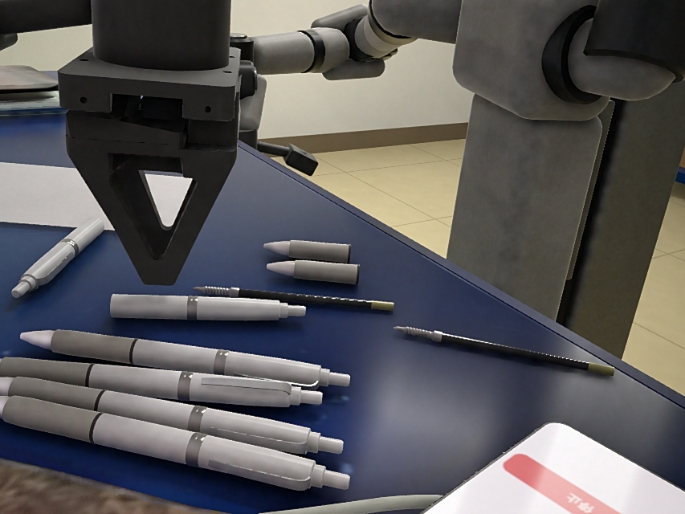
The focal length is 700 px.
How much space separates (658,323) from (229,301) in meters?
1.957

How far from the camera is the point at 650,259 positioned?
0.893 metres

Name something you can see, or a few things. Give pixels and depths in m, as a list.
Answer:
- pen (279, 393): 0.290 m

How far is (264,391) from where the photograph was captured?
290 millimetres

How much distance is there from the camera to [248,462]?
250 mm

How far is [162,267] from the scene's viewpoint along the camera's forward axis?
32.4 centimetres

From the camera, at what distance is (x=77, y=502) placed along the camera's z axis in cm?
23.3

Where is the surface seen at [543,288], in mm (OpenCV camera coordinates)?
(235, 37, 826)

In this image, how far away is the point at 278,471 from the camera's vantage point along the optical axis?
0.249 m

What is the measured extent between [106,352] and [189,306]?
0.051 meters

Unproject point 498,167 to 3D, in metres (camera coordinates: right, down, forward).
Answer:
(0.179, -0.103, 0.809)

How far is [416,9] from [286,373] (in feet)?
2.217

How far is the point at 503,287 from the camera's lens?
0.818 m

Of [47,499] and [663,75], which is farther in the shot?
[663,75]

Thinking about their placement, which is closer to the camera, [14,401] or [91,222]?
[14,401]

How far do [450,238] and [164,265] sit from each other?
0.657 meters

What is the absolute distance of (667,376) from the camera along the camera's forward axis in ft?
5.830

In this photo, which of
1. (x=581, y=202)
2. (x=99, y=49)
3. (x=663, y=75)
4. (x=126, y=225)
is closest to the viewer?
(x=99, y=49)
